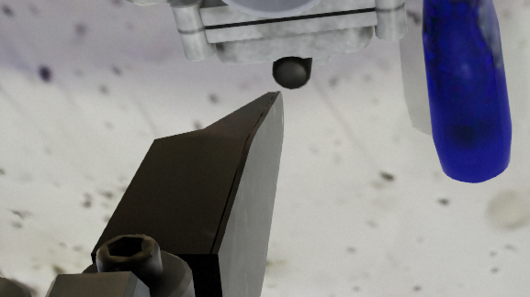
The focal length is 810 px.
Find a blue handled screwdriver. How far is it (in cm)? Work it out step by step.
Position in the image: (466, 38)
Endpoints: (428, 94), (507, 85)
Size in the image = √((507 - 428)² + (94 - 85)²) = 80 px
Actual size ≈ 2.5 cm
Distance = focal length · actual size / size in the image = 810 · 2.5 / 80 = 25.3 cm
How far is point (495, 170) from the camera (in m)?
0.272
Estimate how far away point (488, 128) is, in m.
0.261
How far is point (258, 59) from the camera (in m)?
0.202
